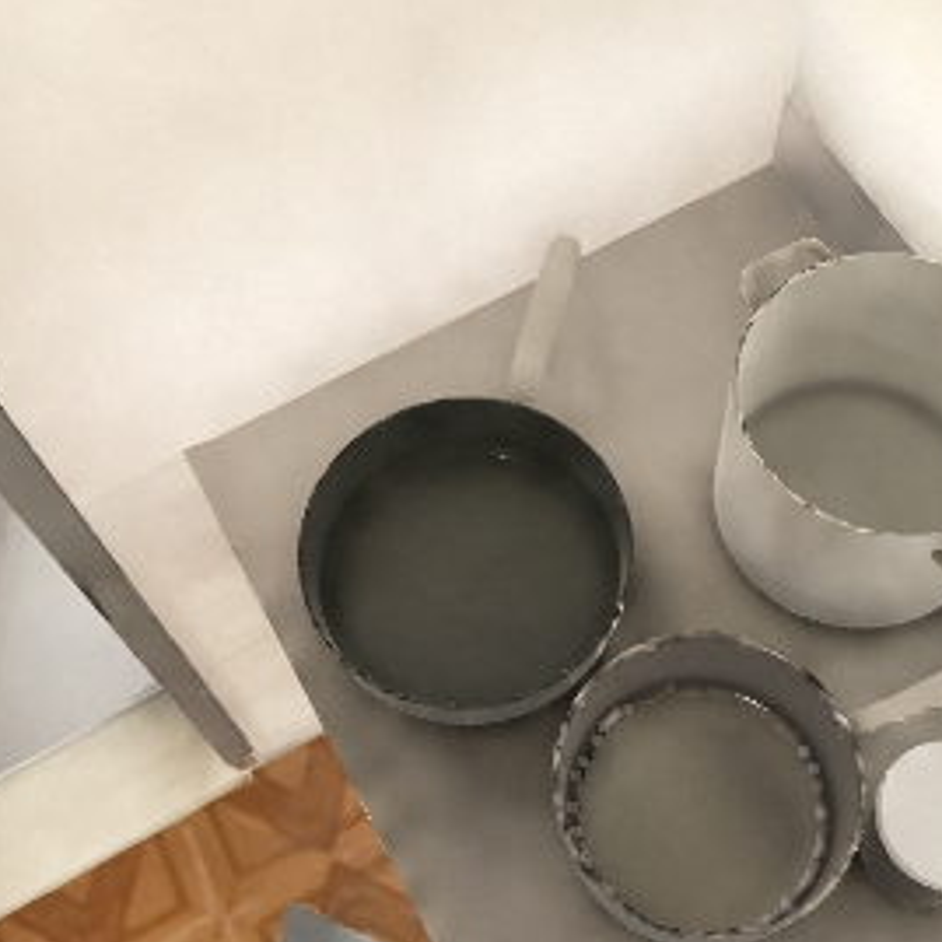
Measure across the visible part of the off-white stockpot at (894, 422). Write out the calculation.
Physical span ≈ 27.2 cm
Endpoints: (868, 626), (917, 256)
Span in pixels = √((917 - 868)² + (626 - 256)²) = 373 px
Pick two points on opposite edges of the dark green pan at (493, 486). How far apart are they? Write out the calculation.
Physical span ≈ 22.5 cm
Endpoints: (413, 406), (619, 612)
Span in pixels = √((619 - 413)² + (612 - 406)²) = 291 px
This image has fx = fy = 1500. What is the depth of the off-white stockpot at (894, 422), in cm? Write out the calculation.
Depth = focal length · physical span / span in pixels = 1500 · 27.2 / 373 = 109.4 cm
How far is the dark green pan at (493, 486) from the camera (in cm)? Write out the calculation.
Depth = focal length · physical span / span in pixels = 1500 · 22.5 / 291 = 116.0 cm
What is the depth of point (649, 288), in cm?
128.6
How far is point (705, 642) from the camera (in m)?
1.058
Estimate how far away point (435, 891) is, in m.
1.075
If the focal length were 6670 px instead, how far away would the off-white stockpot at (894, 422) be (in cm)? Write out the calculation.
Depth = focal length · physical span / span in pixels = 6670 · 27.2 / 373 = 486.4 cm
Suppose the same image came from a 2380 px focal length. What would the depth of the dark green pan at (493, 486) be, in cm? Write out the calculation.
Depth = focal length · physical span / span in pixels = 2380 · 22.5 / 291 = 184.0 cm
